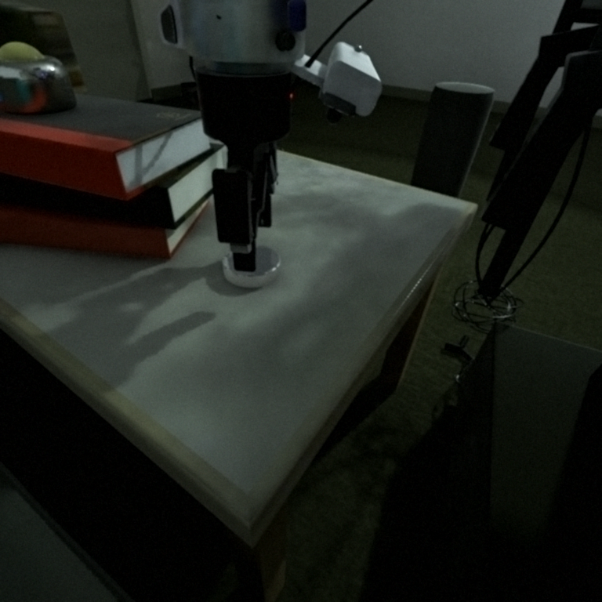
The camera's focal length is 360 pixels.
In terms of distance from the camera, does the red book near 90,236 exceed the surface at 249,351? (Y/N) Y
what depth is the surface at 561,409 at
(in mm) 512
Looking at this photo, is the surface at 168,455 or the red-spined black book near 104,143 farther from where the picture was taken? red-spined black book near 104,143
